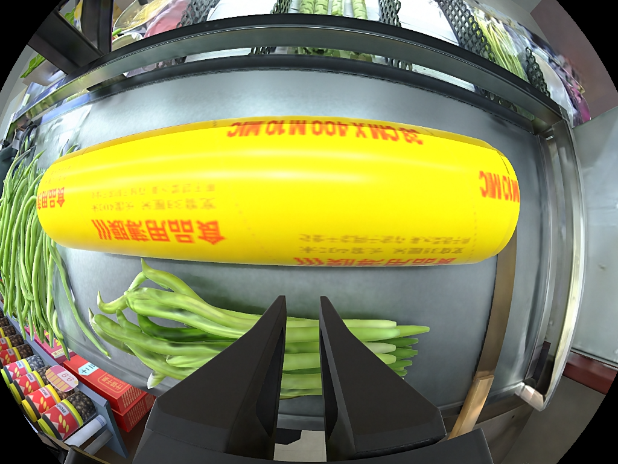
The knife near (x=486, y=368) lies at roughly one hundred seventy-one millimetres from the camera.
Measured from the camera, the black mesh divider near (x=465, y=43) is four hundred forty-nine millimetres away.
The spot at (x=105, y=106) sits one hundred ninety-nine millimetres from the camera.
